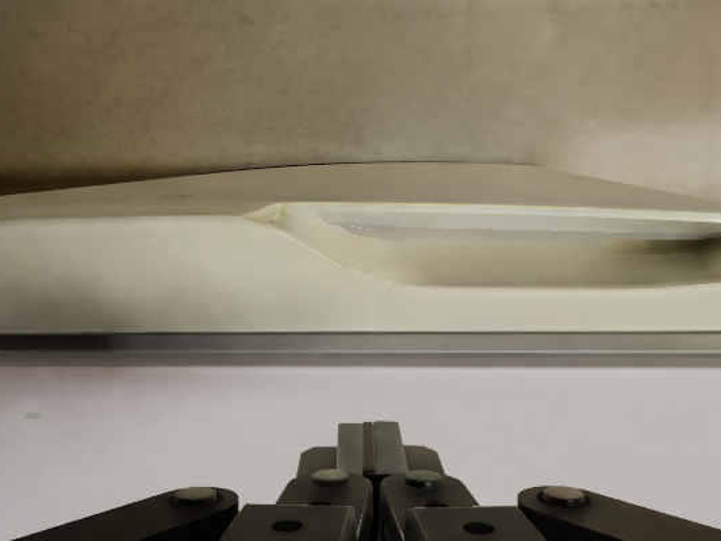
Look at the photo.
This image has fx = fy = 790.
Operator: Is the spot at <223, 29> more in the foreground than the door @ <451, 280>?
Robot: No
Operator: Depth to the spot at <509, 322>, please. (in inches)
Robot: 9.8in
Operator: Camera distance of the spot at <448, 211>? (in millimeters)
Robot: 267mm
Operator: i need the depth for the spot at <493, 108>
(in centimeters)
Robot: 105.0cm
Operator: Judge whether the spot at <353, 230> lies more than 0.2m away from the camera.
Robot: Yes
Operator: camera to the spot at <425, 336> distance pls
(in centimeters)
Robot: 26.4cm
